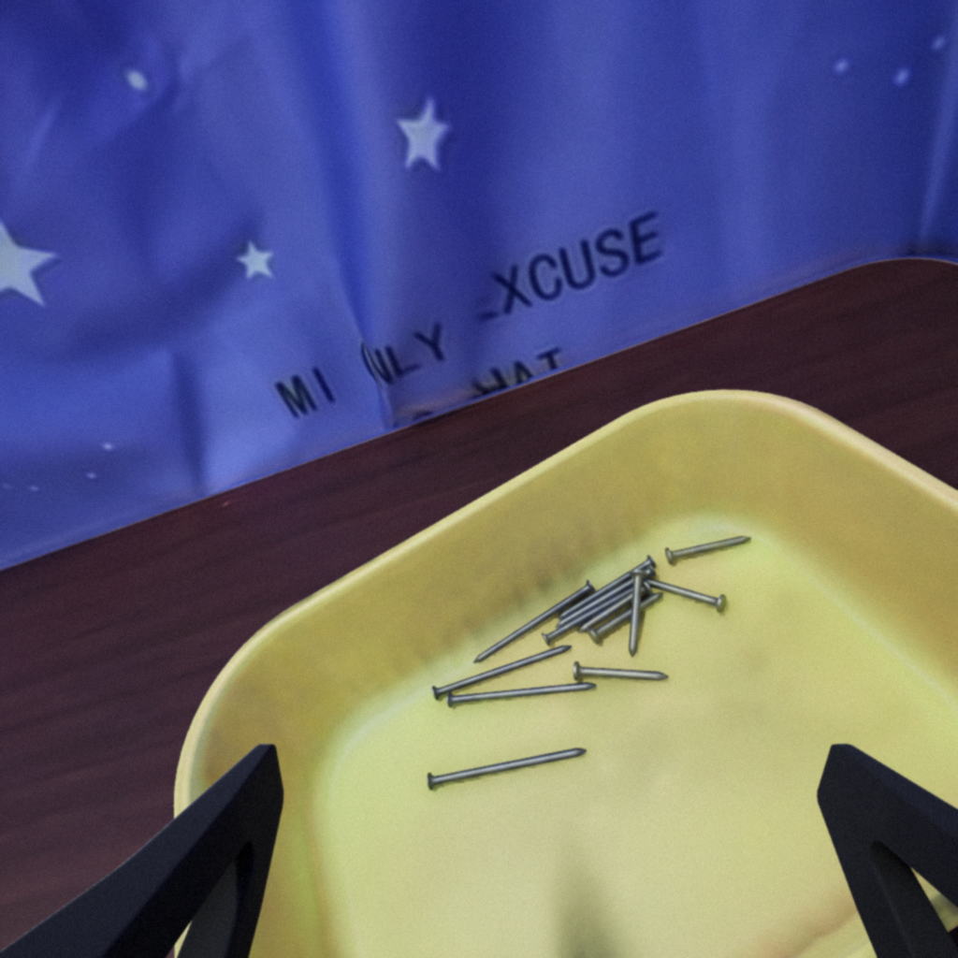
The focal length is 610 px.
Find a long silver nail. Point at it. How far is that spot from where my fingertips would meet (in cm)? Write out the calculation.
Where the fingertips would meet: pixel (551, 768), depth ~ 11.1 cm
Long silver nail: pixel (576, 753), depth ~ 22.0 cm
Forward = object depth - fingertip depth = 22.0 - 11.1 = 10.9 cm
Right of the fingertips ~ 2.2 cm
Down from the fingertips ~ 4.6 cm
Distance = sqrt(forward**2 + right**2 + down**2) = sqrt(10.9**2 + 2.2**2 + 4.6**2) = 12.0 cm
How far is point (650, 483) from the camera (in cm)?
25.7
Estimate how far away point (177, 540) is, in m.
0.40
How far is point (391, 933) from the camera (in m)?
0.20
